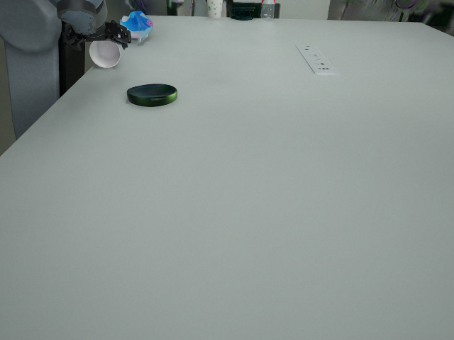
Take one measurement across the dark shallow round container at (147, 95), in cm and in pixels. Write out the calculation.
Real span ≈ 9.9 cm
Edge pixels: (127, 95), (177, 95)
Span in pixels = 177 − 127 = 50 px
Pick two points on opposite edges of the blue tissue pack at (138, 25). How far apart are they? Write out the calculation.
Real span ≈ 8.0 cm
Edge pixels: (129, 14), (146, 34)
Span in pixels = √((146 − 129)² + (34 − 14)²) = 26 px
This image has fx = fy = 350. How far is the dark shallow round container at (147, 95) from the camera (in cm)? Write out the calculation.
Distance = focal length × real span / span in pixels = 350 × 9.9 / 50 = 69.3 cm
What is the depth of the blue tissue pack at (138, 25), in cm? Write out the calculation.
Distance = focal length × real span / span in pixels = 350 × 8.0 / 26 = 107.7 cm
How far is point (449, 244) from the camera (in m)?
0.398
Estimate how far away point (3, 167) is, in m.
0.504
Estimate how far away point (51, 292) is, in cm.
33.1
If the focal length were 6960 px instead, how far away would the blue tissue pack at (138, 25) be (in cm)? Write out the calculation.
Distance = focal length × real span / span in pixels = 6960 × 8.0 / 26 = 2141.5 cm
